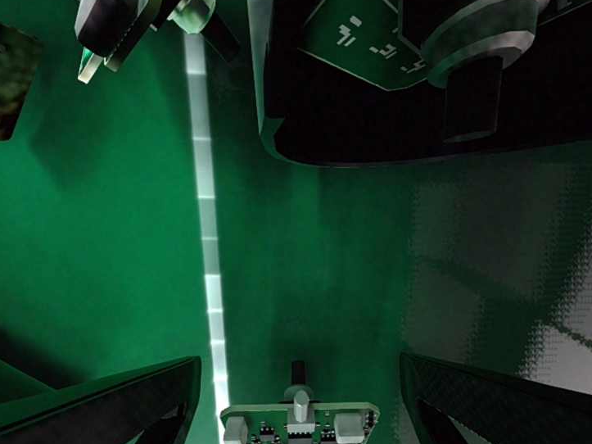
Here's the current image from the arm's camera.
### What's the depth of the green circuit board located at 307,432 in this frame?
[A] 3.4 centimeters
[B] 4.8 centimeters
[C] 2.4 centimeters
[B] 4.8 centimeters

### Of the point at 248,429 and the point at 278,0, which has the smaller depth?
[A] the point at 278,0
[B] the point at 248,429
[A] the point at 278,0

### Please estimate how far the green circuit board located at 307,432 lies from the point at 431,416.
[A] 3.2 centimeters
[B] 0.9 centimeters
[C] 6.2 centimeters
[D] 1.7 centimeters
[A] 3.2 centimeters

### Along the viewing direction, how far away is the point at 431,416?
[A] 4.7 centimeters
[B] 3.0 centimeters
[A] 4.7 centimeters

